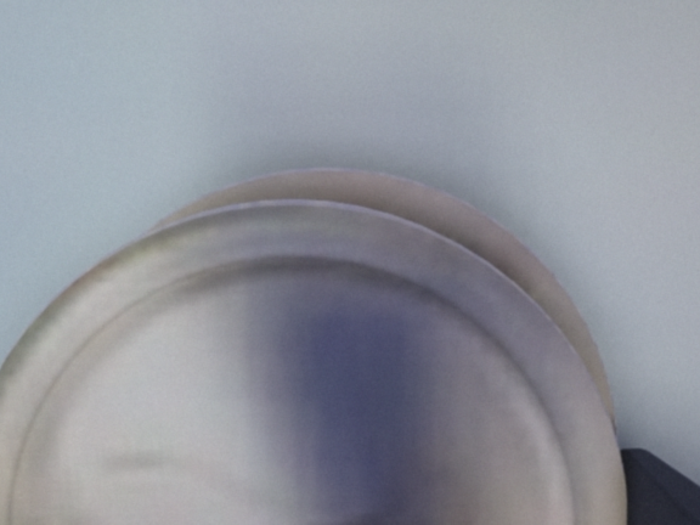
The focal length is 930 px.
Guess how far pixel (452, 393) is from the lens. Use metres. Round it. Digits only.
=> 0.11
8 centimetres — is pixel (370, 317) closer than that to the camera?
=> no
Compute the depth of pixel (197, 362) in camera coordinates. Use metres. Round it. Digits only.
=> 0.11
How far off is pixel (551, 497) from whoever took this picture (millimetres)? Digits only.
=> 109
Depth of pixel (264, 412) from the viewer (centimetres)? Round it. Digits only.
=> 11
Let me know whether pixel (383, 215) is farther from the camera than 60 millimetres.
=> yes
